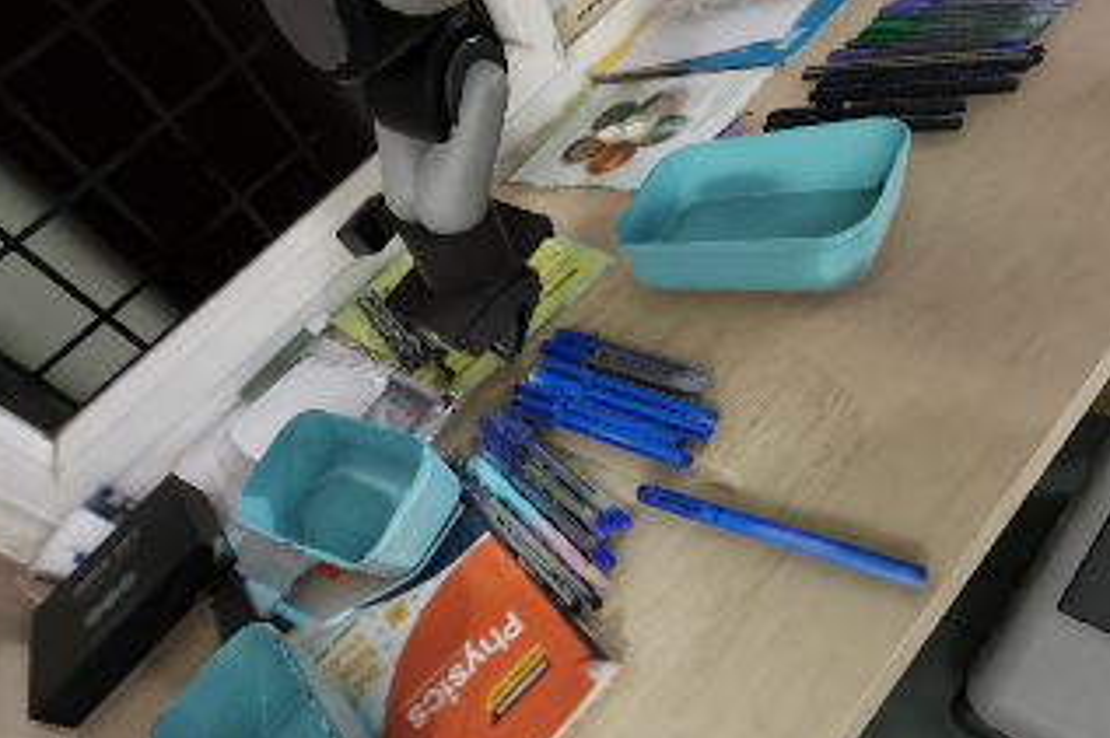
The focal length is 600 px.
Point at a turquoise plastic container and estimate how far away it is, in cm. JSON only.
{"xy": [747, 218], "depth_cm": 45.7}
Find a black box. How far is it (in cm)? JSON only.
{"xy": [162, 529], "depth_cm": 49.5}
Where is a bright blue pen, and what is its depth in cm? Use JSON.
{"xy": [866, 564], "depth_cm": 27.0}
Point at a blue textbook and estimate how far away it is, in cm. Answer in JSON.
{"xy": [789, 47], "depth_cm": 57.8}
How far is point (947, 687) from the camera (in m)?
0.839
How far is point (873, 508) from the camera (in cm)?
29.3
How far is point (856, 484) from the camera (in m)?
0.304
